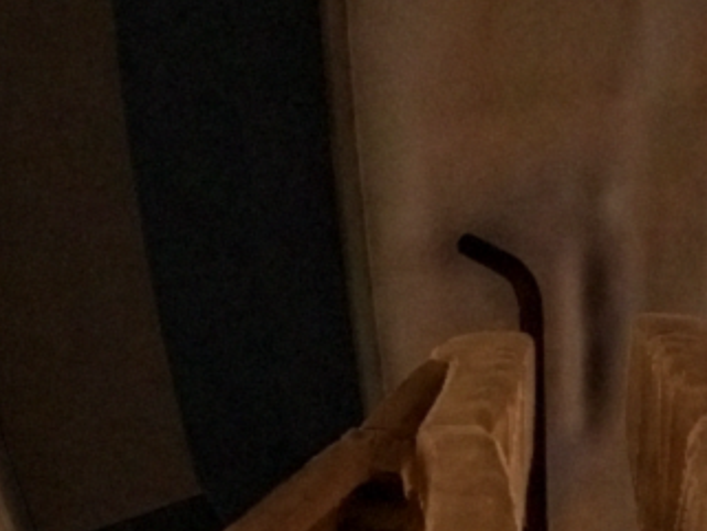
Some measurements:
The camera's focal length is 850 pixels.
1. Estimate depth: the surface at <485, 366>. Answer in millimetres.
114 mm
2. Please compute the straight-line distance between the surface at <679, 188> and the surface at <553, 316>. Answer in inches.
2.6 in
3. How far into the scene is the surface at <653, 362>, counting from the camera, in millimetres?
108 mm
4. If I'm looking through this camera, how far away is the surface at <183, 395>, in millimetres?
715 mm
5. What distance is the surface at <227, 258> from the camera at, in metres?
0.704 m
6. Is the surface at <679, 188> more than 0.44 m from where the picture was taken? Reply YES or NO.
NO
